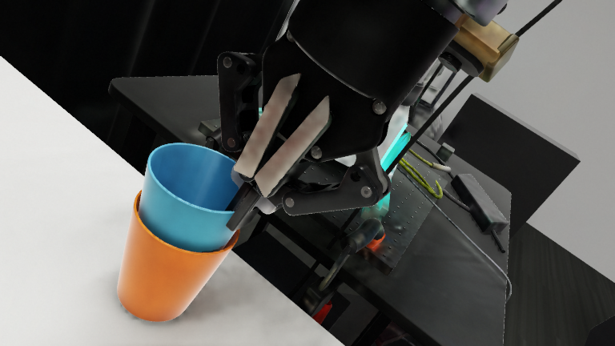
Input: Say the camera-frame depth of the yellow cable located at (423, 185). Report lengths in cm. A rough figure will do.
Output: 76 cm
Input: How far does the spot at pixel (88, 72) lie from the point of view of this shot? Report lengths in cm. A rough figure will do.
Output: 122 cm
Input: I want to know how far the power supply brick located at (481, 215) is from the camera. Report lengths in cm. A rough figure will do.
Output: 79 cm
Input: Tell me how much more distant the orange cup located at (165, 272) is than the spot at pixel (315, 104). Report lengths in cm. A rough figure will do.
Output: 5 cm
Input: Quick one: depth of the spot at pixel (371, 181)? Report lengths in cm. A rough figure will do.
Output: 22 cm
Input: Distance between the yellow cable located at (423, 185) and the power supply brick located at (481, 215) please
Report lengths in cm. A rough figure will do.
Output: 13 cm
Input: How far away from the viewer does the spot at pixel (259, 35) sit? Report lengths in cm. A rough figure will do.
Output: 175 cm
